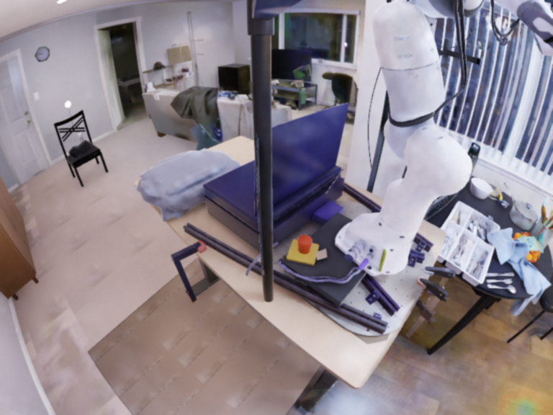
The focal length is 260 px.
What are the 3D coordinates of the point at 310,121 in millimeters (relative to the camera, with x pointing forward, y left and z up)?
(663, -92, 232)

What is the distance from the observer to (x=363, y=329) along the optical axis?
1.840 feet

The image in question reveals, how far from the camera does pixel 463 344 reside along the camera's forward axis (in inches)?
48.17

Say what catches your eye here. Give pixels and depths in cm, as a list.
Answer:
- lidded saucepan [526,210]: 99.9 cm
- utensil holder [537,231]: 86.9 cm
- cutlery tray [460,230]: 100.9 cm
- light blue towel [507,248]: 85.1 cm

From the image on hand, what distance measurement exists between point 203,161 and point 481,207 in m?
1.54

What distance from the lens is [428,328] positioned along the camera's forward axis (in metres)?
1.36

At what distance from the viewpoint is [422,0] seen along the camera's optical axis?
0.823 ft

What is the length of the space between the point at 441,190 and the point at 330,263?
358 millimetres

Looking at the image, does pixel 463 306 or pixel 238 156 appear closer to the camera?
pixel 238 156

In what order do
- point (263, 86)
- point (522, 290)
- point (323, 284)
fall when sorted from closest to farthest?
1. point (263, 86)
2. point (323, 284)
3. point (522, 290)

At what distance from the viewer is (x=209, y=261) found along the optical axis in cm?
74.8

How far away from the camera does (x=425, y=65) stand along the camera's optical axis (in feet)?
1.03

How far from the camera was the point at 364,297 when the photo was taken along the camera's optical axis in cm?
63.4

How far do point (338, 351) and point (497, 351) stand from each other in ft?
5.41

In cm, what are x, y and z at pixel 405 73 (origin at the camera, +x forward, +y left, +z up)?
(33.6, -20.6, 21.3)

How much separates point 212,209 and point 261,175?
0.51m

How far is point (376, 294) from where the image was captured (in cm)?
61.3

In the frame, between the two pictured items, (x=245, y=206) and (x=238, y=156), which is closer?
(x=245, y=206)
